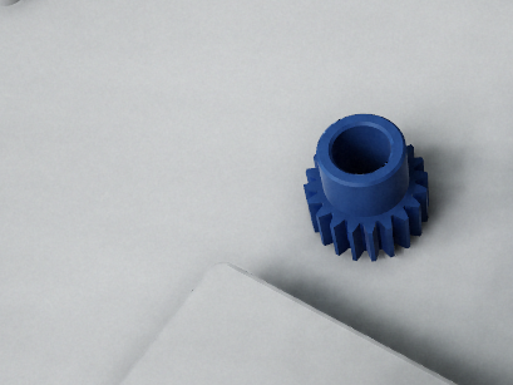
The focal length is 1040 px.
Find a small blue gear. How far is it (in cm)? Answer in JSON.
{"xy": [353, 192], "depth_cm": 17.8}
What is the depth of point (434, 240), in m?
0.193
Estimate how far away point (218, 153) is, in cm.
20.7
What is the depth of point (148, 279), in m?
0.192
